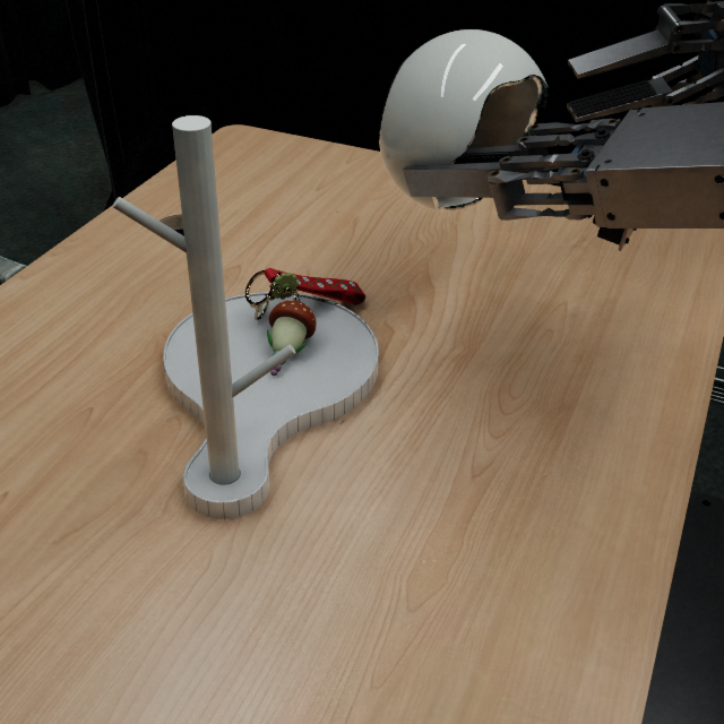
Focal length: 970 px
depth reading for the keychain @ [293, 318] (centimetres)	75.0
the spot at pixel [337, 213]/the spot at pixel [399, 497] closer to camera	spot at pixel [399, 497]
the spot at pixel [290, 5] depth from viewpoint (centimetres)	210.1
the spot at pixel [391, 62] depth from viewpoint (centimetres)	206.3
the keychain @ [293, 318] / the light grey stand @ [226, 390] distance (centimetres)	16.6
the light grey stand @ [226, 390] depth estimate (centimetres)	59.5
